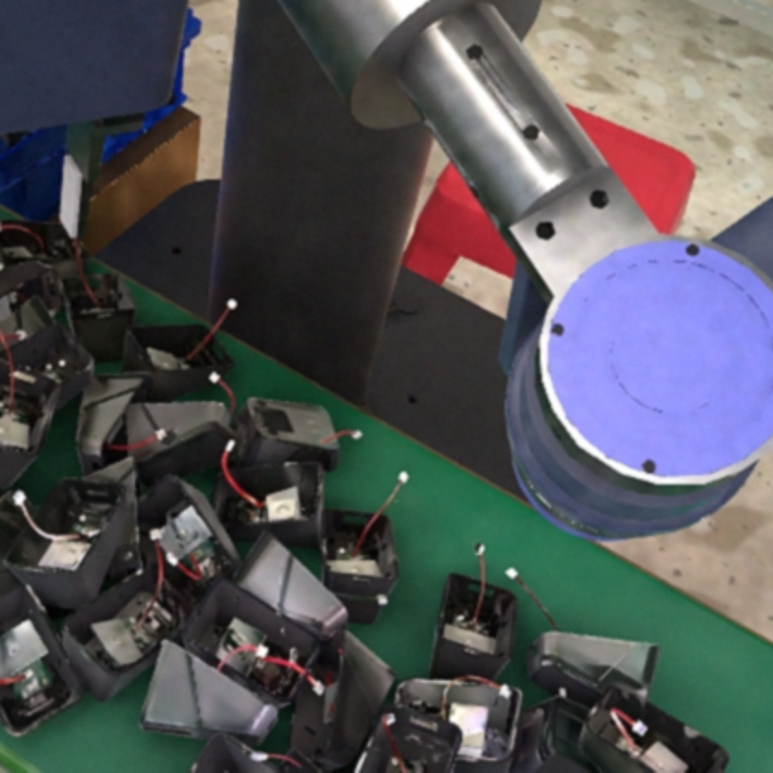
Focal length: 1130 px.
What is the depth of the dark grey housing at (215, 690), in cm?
55.0
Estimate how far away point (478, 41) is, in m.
0.337
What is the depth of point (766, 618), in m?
1.582
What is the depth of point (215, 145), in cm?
206.2
